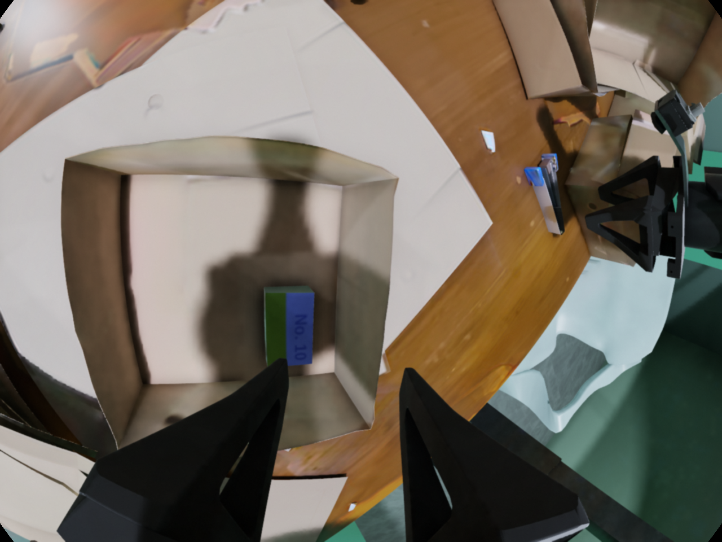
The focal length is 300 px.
the cardboard box located at (557, 78) ↔ the staple box located at (291, 313) distance	31.6 centimeters
further back: the point at (212, 205) or the cardboard box located at (557, 78)	the cardboard box located at (557, 78)
foreground pick, the stapler located at (550, 192) vs the staple box located at (291, 313)	the staple box
the point at (272, 428) depth value	8.7 centimeters
deeper object, the point at (595, 291) vs the point at (351, 416)	the point at (595, 291)
